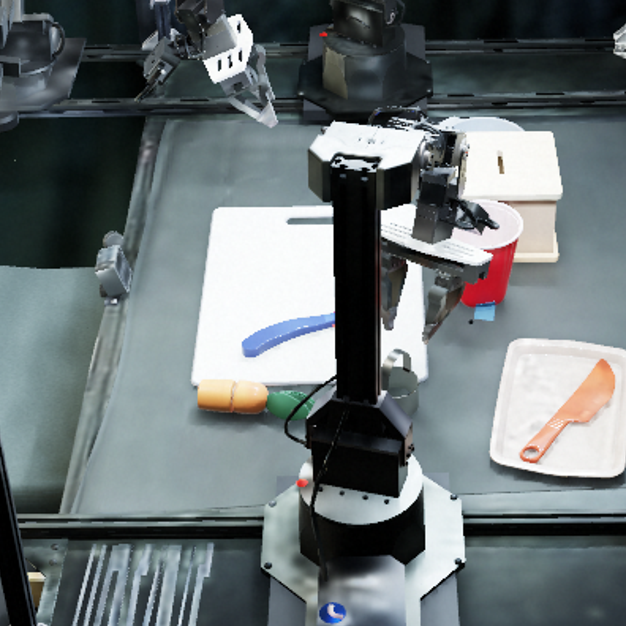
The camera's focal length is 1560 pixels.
Seen from the camera, the point at (26, 29) lies at a depth of 2.30 m.
Going straight from the toy knife @ (574, 407) to the orange toy carrot @ (245, 399) covers 0.38 m.
The blue handled utensil @ (266, 337) lies at a distance from the tray @ (536, 381) of about 0.33 m.
The estimated distance from the point at (26, 29) to the point at (460, 84) is 0.66 m.
Judging by eye, the blue handled utensil @ (266, 337) is 1.88 m from the camera.
In this image, the depth of the orange toy carrot @ (245, 399) is roughly 1.79 m.
